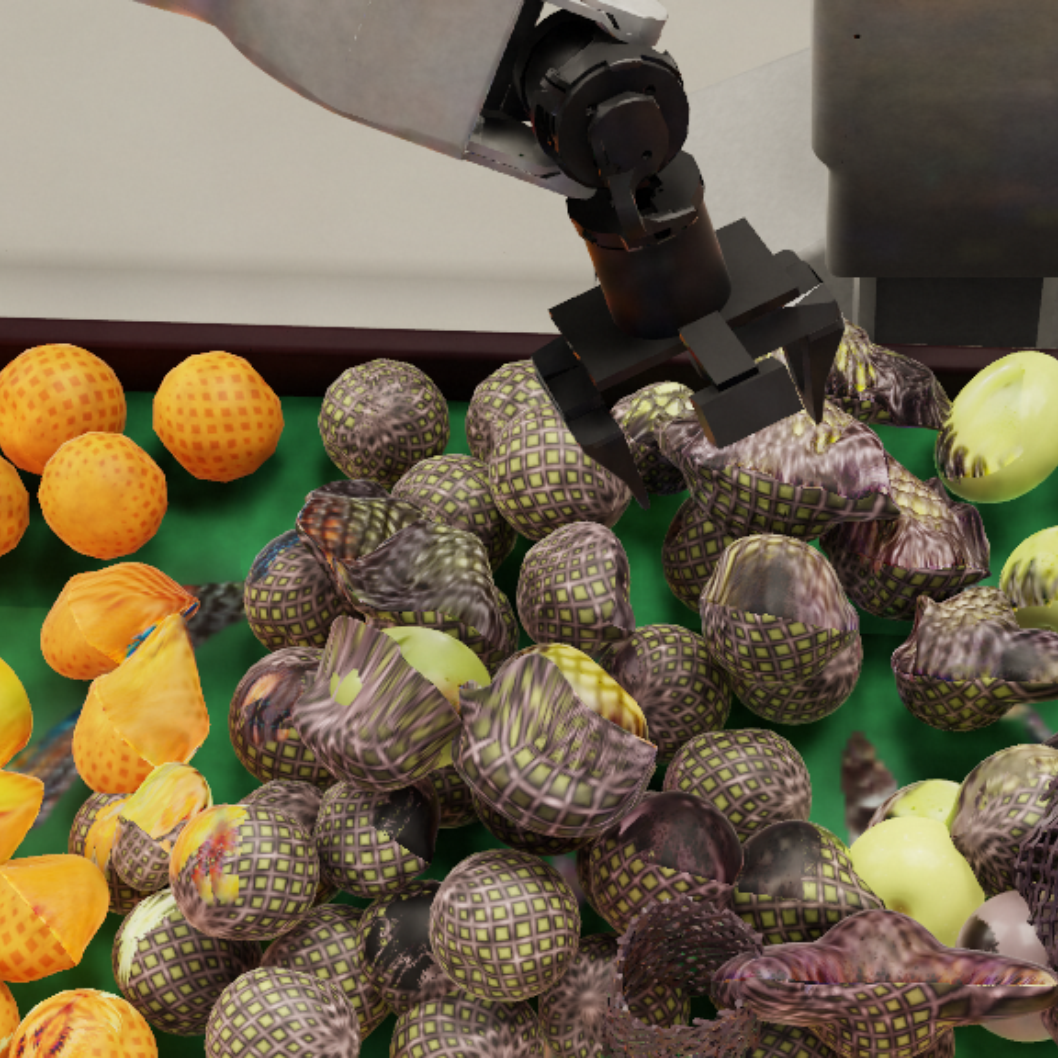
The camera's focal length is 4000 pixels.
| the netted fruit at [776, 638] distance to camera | 6.5 feet |
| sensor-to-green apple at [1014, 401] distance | 6.9 feet |
